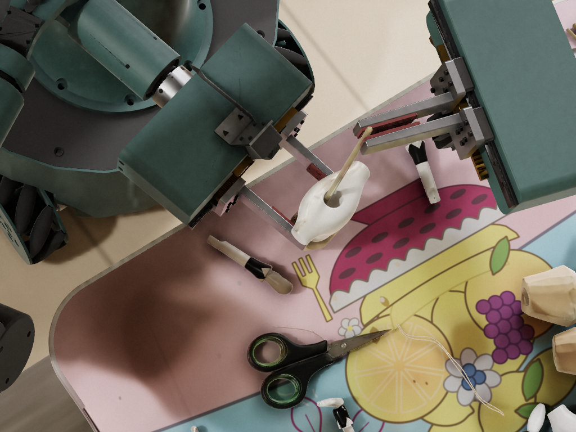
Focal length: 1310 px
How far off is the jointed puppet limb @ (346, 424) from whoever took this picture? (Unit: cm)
Approx. 104 cm.
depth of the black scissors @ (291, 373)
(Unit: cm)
Approx. 105 cm.
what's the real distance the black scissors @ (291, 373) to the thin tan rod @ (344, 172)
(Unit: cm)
Approx. 20 cm.
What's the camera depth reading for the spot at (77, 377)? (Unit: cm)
Approx. 103 cm.
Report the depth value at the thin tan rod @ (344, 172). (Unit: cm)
Approx. 93 cm.
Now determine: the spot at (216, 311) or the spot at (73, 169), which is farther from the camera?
The spot at (73, 169).
